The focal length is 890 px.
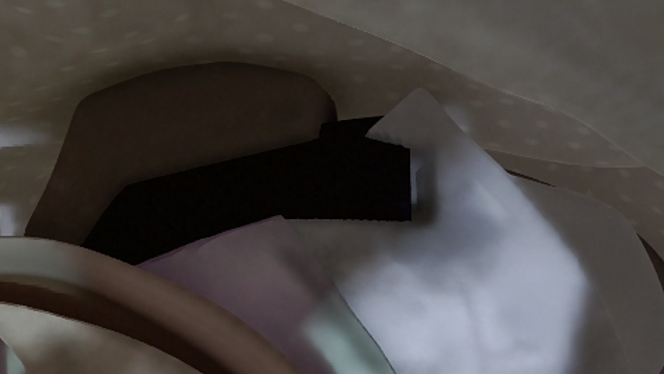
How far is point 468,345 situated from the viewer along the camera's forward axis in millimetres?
280

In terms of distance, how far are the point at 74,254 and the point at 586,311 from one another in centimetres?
15.7

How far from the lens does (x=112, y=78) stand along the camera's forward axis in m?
0.302

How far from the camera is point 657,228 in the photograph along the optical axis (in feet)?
1.345

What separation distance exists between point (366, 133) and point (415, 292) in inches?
2.29

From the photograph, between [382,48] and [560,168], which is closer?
[382,48]

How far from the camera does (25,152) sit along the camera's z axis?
0.344 metres

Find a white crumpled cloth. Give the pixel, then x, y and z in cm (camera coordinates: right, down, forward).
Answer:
(519, 295), at (5.8, 3.4, 27.9)

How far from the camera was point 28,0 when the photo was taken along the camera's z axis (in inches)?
8.95

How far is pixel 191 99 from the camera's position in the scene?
29.4 centimetres

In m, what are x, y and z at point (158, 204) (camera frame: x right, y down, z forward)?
(-0.059, 0.006, 0.299)

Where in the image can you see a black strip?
[324,176]

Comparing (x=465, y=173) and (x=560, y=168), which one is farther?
(x=560, y=168)

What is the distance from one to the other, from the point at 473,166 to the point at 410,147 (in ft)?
0.073

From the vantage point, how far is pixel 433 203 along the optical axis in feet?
0.980

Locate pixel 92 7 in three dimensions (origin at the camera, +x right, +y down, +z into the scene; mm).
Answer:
(-63, -47, 235)

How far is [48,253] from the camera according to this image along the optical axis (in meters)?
0.246

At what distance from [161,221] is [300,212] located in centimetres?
4.8
